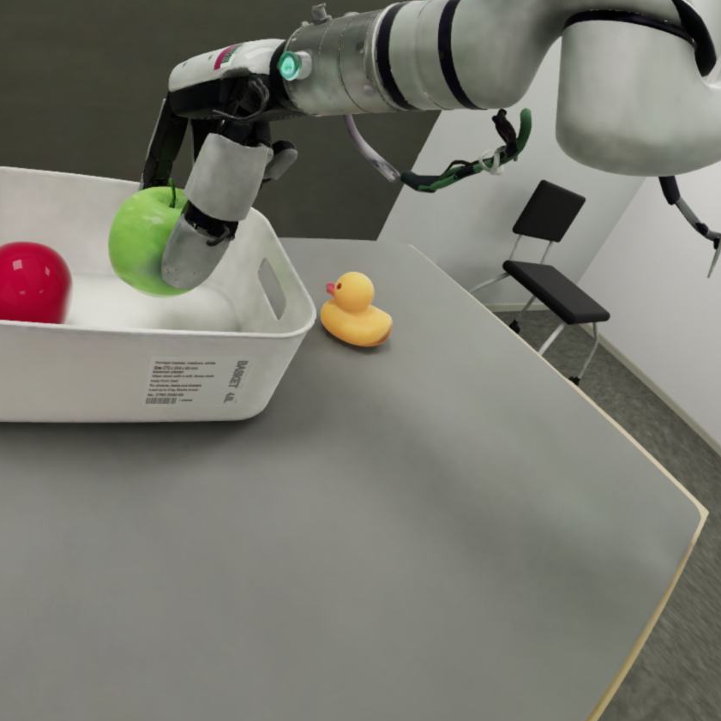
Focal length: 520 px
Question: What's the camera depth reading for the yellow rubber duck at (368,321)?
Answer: 50.7 cm

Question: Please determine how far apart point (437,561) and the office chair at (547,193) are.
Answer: 199.7 cm

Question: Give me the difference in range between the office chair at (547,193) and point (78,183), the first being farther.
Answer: 162.3 cm

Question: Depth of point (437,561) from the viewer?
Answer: 34.3 cm

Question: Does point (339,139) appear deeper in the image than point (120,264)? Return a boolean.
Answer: True

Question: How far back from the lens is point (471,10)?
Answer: 17.8 cm

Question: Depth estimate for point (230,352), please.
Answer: 31.0 cm

